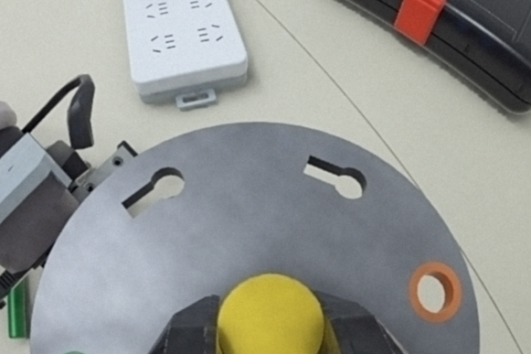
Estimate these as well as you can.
In the end effector frame, what up/down move lines me up with the white power strip seen at (174,25)?
(1) up by 3.3 inches
(2) down by 3.3 inches
1
If the hand keeps moving straight where it points, how far until the fingertips are level with the white power strip seen at (174,25)?
(1) 9.4 inches
(2) 6.0 inches
1
gap between jaw tips and the green rod?
(1) 35.7 inches
(2) 16.7 inches
(3) 7.8 inches
3
Relative to the TCP, is the white power strip seen at (174,25) off to the right?
(1) No
(2) Yes
1
